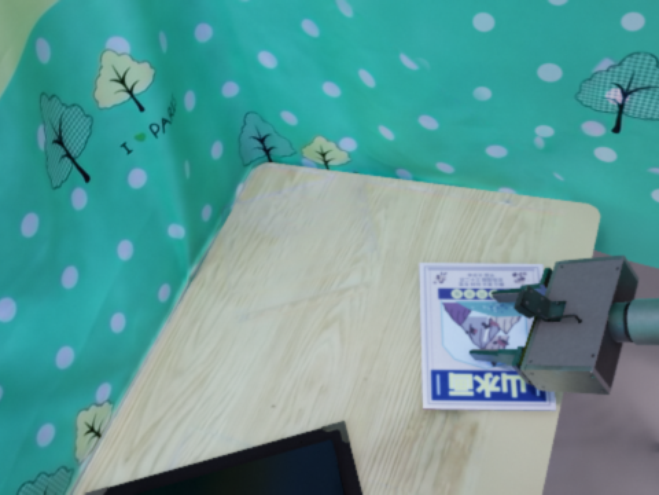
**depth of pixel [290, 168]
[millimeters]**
1112 millimetres.

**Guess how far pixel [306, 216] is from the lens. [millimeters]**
1048 millimetres.

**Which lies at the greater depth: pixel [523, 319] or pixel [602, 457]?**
Pixel [602, 457].

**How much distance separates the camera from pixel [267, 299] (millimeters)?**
971 millimetres.

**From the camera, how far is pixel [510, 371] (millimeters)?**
847 millimetres.

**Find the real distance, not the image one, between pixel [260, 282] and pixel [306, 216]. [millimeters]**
128 millimetres.

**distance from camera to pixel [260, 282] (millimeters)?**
990 millimetres.

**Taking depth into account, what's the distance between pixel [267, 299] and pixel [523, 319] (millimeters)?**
339 millimetres.

